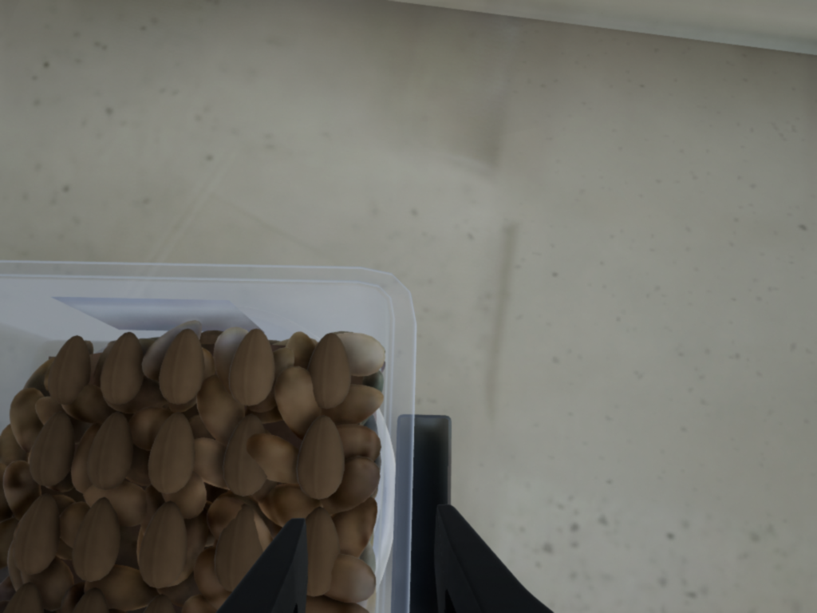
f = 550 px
Does the end effector need a leftward or rightward shift to align with the almond at (249, 381)?
A) right B) left
Answer:
B
How should the TCP move, along its own three axes, to reach the surface at (222, 343)?
A) right by 5 cm, then up by 1 cm, then forward by 8 cm B) left by 5 cm, then up by 1 cm, then forward by 8 cm
Answer:
B
Approach-axis distance from fingertips to the surface at (116, 393), please.
A) 4 cm B) 7 cm
Answer:
B
does the surface at (213, 455) fall within 17 cm of gripper tips
A) No B) Yes
Answer:
B
Would the gripper have to move left or right to meet the surface at (116, 393)?
A) right B) left
Answer:
B
